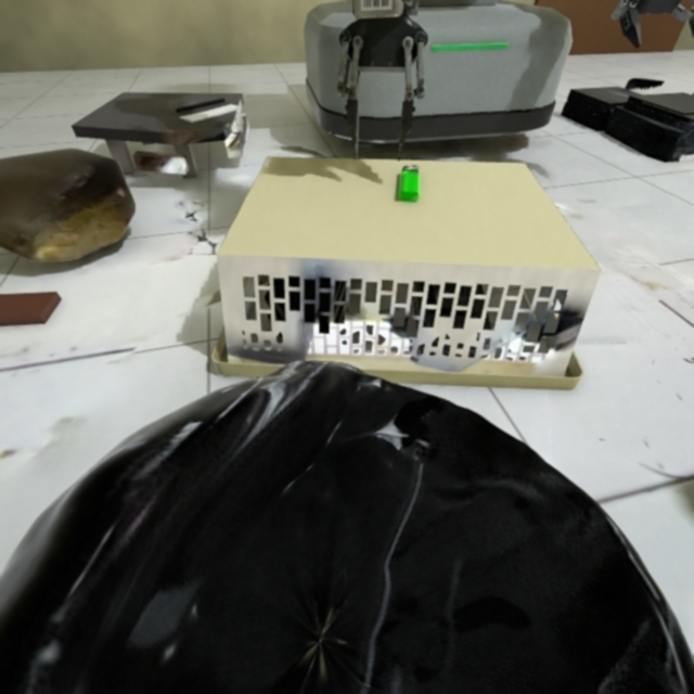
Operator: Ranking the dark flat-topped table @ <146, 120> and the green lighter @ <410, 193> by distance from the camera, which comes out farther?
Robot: The dark flat-topped table
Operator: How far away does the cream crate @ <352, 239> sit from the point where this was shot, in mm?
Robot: About 394 mm
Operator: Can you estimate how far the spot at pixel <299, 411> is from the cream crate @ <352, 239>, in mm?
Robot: About 219 mm
